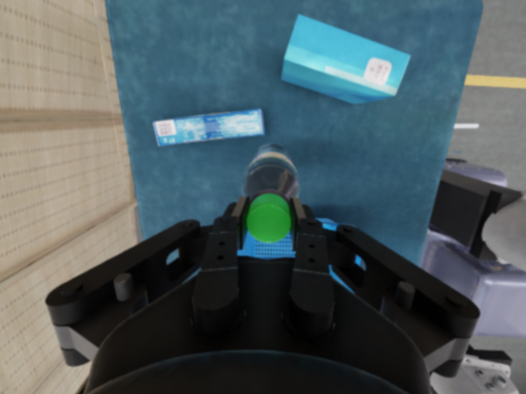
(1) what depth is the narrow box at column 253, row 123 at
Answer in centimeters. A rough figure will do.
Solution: Roughly 41 cm
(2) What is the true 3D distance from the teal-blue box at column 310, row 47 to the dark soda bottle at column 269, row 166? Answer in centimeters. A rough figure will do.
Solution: Roughly 18 cm
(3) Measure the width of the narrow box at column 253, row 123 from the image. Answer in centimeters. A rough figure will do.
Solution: Roughly 5 cm
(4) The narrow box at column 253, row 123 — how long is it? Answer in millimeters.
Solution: Roughly 216 mm
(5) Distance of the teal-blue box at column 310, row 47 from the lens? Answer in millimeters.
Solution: Roughly 271 mm
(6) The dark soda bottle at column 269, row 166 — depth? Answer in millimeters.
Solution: Roughly 197 mm
